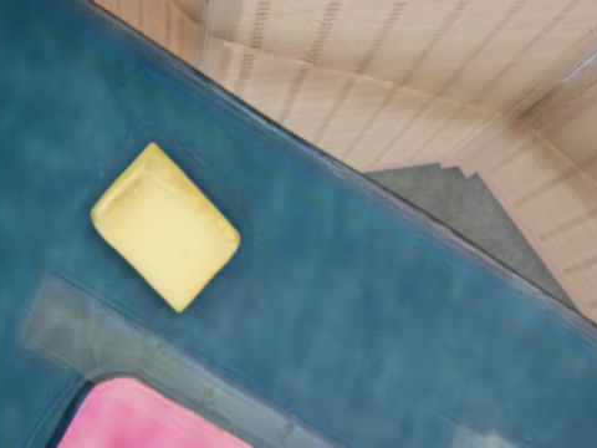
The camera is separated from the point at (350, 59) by 91.9 cm.
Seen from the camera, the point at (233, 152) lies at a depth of 70.0 cm.
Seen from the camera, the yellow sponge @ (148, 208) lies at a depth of 64.5 cm.
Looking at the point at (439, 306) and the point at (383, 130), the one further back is the point at (383, 130).
